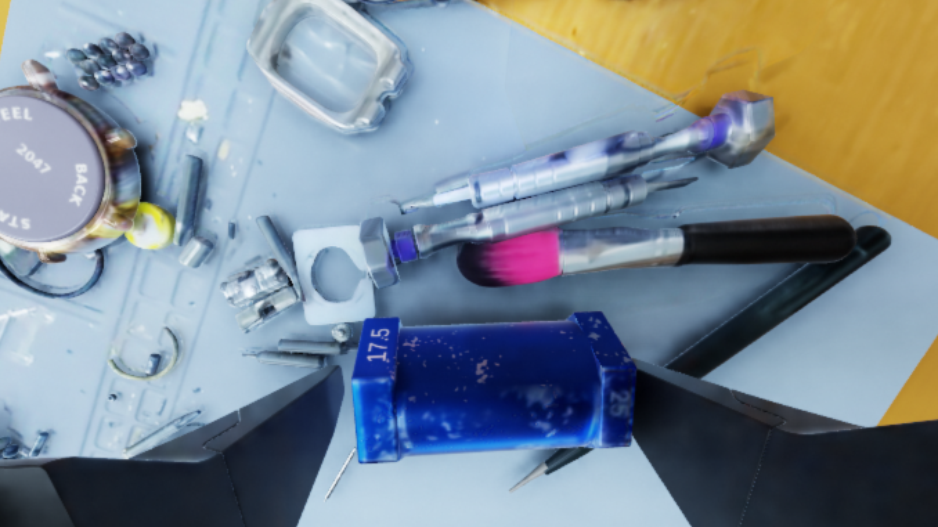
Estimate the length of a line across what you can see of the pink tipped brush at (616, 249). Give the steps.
Actual span ~ 12.1 cm
Opposite edges: (456, 262), (856, 232)
Apparent span = sqrt((856 - 456)**2 + (262 - 232)**2) = 401 px
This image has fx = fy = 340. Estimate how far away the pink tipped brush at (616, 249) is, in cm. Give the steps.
Distance = focal length * actual span / apparent span = 340 * 12.1 / 401 = 10.3 cm
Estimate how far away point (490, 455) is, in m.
0.129
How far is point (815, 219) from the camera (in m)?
0.105
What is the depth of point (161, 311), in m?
0.113
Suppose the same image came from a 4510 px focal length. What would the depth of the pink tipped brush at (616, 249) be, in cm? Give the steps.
Distance = focal length * actual span / apparent span = 4510 * 12.1 / 401 = 136.1 cm
